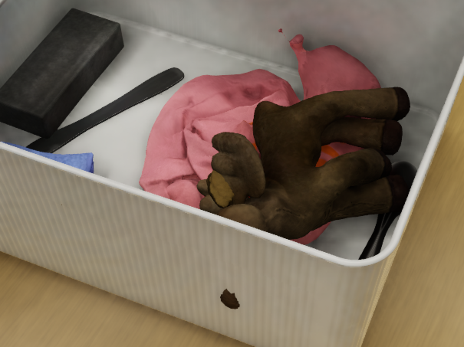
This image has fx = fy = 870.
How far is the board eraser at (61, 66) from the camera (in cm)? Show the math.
Physical size ≈ 13.0 cm
Endpoints: (13, 127), (102, 17)
Size in the image = √((102 - 13)² + (127 - 17)²) = 141 px
Depth = focal length × physical size / size in the image = 870 × 13.0 / 141 = 80.2 cm
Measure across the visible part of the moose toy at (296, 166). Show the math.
Physical size ≈ 16.0 cm
Endpoints: (198, 181), (394, 153)
Size in the image = √((394 - 198)² + (181 - 153)²) = 198 px
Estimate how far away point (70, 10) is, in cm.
79.6
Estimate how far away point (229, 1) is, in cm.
76.5
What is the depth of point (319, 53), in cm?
74.5
